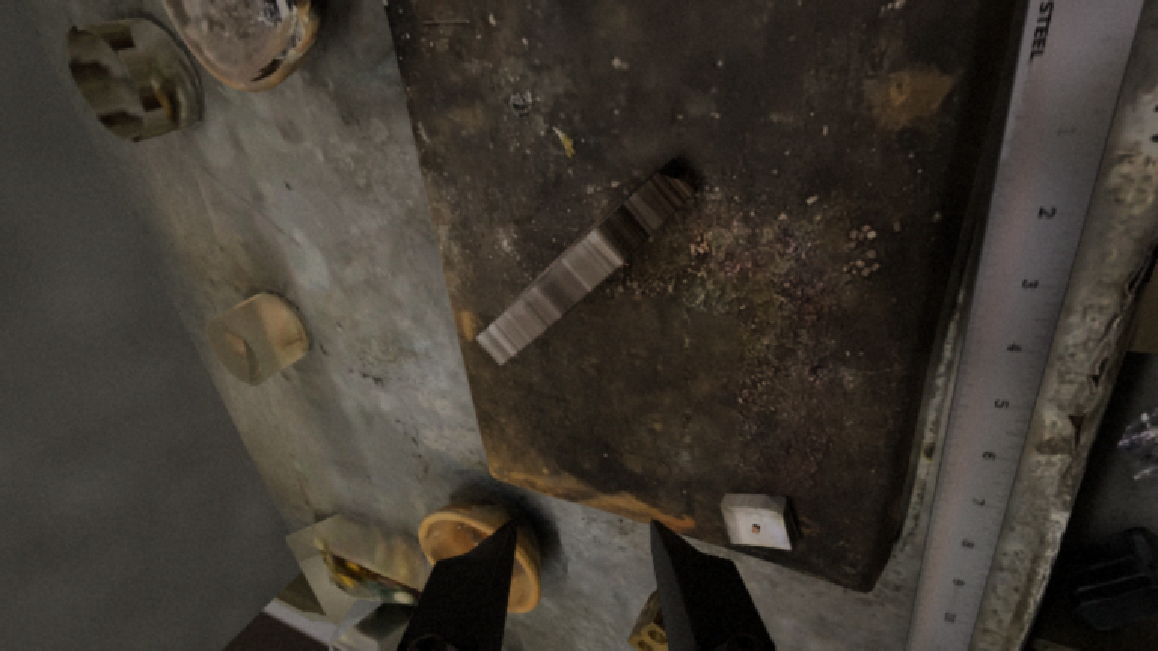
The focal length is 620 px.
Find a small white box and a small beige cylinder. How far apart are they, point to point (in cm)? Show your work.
Small white box: pixel (748, 510), depth ≈ 27.6 cm
Small beige cylinder: pixel (258, 321), depth ≈ 41.1 cm
Difference across the image ≈ 30.0 cm
Depth difference = 41.1 - 27.6 = 13.5 cm
Distance = √(difference across the image² + depth difference²) = √(30.0² + 13.5²) = 32.9 cm
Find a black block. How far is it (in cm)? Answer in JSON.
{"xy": [1130, 586], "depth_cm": 43.1}
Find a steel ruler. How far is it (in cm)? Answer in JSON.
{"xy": [977, 463], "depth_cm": 25.1}
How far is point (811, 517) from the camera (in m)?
0.27
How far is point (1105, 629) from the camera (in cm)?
45.0
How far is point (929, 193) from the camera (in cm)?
18.7
